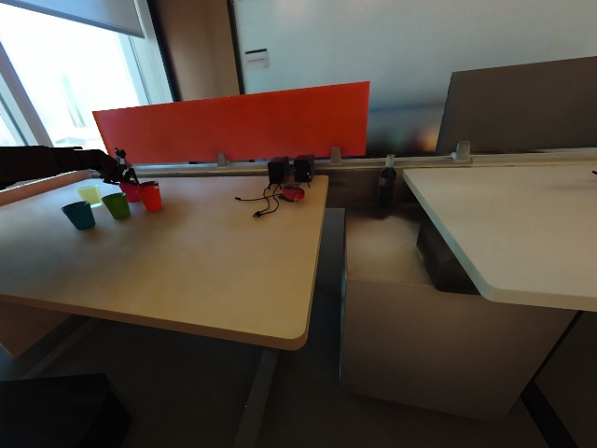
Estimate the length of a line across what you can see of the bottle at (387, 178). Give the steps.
True size: about 23.4 cm
Edge pixels: (383, 206), (391, 154)
Apparent size = sqrt((391 - 383)^2 + (206 - 154)^2) = 53 px
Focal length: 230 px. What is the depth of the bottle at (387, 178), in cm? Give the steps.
Depth = focal length * true size / apparent size = 230 * 23.4 / 53 = 101.5 cm
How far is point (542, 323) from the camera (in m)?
0.60
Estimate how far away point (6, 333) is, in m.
1.19
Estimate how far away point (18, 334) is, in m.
1.24
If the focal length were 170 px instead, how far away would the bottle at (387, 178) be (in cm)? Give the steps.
Depth = focal length * true size / apparent size = 170 * 23.4 / 53 = 75.1 cm
